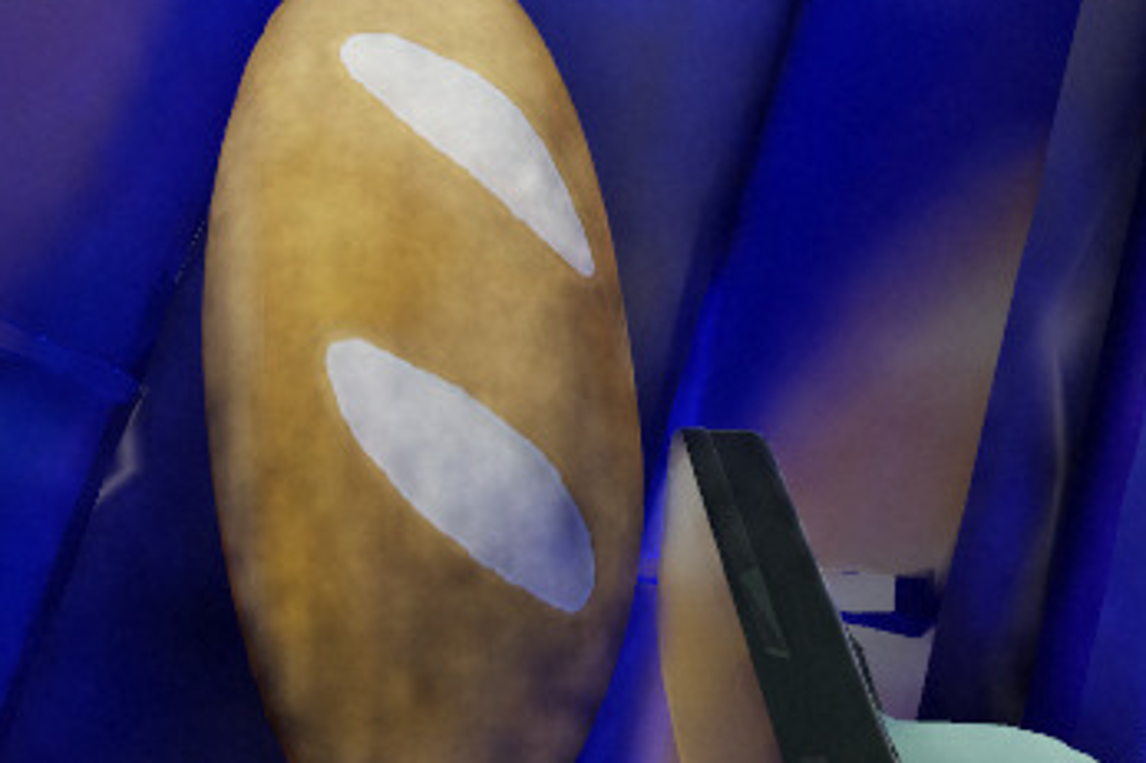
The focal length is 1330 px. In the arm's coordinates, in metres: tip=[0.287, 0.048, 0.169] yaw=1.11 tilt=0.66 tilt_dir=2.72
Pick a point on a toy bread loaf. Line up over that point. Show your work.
Toy bread loaf: pixel (480, 473)
Where the gripper would land: (319, 506)
Error right in the image ~ 0.021 m
Error up in the image ~ 0.005 m
Image right, in the arm's axes = (cos(yaw), sin(yaw)) = (cos(1.11), sin(1.11)) = (0.445, 0.896)
Image up, in the arm's axes = (-sin(yaw), cos(yaw)) = (-0.896, 0.445)
Move = error right * image right + error up * image up = 0.021 * (0.445, 0.896) + 0.005 * (-0.896, 0.445) = (0.005, 0.021) m
Goal = tip + move = (0.287, 0.048) + (0.005, 0.021) = (0.292, 0.069) m
Distance to move = sqrt(0.005**2 + 0.021**2) = 0.022 m
Already lined up (within 0.02 m)? 0.022 >= 0.02, so no
